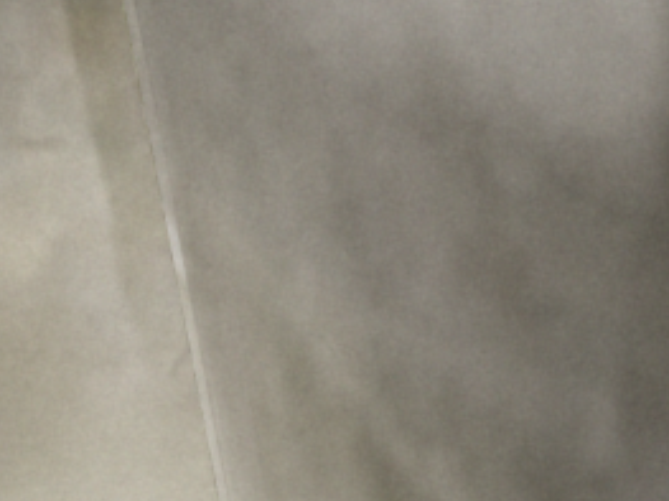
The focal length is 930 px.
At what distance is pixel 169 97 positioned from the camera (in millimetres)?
211

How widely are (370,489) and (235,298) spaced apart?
0.214 ft

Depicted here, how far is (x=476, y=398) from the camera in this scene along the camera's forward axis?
107mm

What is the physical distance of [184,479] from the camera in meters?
0.945

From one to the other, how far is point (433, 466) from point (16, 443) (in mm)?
790

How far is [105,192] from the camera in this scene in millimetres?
771

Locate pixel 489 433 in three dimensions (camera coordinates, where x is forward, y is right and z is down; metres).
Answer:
(0.107, 0.017, 0.021)

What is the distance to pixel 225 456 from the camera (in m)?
0.280

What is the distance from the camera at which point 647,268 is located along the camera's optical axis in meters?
0.073

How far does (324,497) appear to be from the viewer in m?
0.184

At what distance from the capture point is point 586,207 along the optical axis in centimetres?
7.7

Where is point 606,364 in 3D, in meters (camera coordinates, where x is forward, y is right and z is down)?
(0.082, 0.023, 0.010)

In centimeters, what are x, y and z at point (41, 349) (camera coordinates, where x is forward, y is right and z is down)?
(81.0, -25.8, 8.7)

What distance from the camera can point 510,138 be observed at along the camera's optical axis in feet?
0.277
